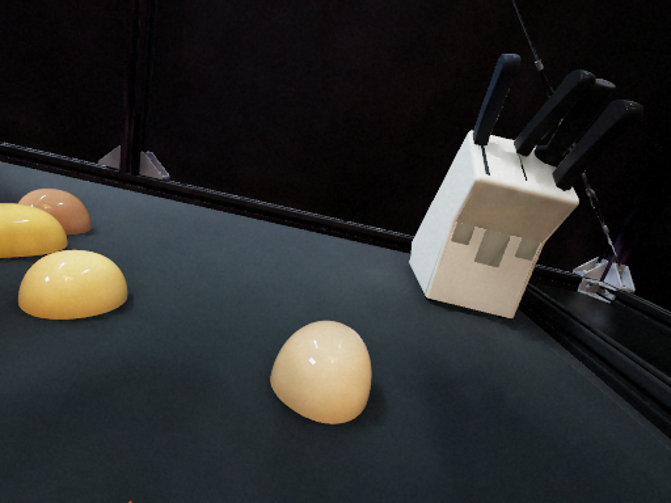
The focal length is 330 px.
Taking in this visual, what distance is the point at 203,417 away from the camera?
0.374 feet

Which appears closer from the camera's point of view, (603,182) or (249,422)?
(249,422)

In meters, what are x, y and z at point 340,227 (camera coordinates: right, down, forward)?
(0.005, -0.029, 0.400)

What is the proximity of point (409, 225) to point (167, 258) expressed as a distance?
0.959ft

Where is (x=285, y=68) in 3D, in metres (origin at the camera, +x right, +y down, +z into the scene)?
(-0.057, -0.205, 0.375)

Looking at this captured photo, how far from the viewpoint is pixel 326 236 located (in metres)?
0.397

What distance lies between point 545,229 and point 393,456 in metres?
0.194

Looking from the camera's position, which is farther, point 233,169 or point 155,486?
point 233,169

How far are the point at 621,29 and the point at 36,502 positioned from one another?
1.858 ft

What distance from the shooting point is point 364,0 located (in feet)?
1.169

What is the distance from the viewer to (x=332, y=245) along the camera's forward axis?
0.363 meters

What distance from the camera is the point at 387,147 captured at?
0.399 m

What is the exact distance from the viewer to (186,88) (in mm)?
380

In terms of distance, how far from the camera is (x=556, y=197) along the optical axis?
21.5 centimetres

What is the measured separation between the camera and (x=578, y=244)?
17.05 inches

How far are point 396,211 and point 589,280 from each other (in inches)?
9.97

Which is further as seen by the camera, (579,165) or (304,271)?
(304,271)
